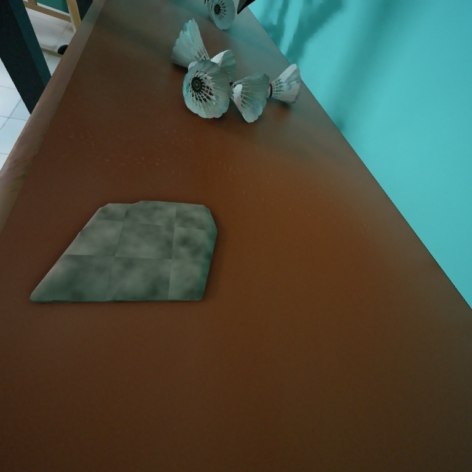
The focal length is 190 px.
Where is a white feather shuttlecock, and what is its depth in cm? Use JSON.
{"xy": [228, 13], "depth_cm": 53.3}
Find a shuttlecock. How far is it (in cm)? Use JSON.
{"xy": [195, 85], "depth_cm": 28.5}
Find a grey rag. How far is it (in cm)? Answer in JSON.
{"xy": [161, 250], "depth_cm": 14.7}
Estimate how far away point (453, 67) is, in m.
0.266
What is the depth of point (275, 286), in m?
0.171
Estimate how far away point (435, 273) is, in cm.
26.6
